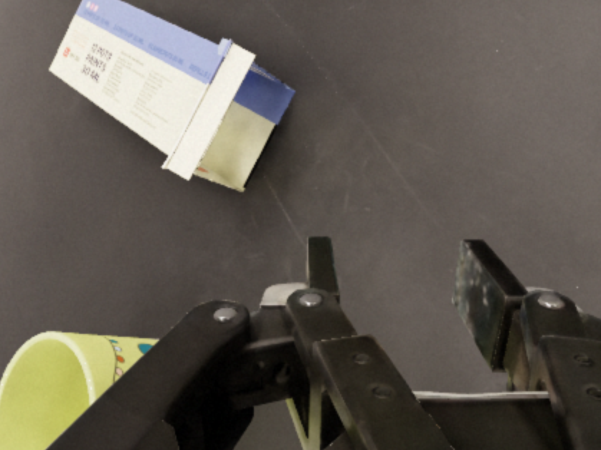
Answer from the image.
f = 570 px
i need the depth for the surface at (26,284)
47.8 centimetres
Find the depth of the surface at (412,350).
27.2 centimetres
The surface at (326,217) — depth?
31.7 centimetres
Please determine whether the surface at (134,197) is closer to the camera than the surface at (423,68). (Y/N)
N
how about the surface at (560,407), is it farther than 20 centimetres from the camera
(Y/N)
N
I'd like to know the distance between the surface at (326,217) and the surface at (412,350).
8.8 centimetres
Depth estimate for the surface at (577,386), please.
9.1 centimetres
